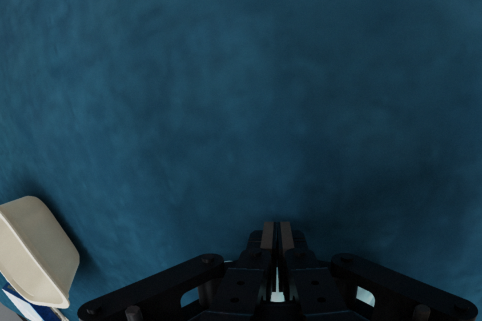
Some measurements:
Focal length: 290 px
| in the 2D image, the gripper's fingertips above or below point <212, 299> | above |
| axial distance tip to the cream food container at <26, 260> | 11.4 cm |
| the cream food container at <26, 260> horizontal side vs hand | left |
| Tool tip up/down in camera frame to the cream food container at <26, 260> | down |
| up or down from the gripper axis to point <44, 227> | down |
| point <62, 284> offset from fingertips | 19.6 cm left, then 6.7 cm down, then 3.9 cm forward |
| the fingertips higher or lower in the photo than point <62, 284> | higher |
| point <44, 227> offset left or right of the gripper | 21.5 cm left |
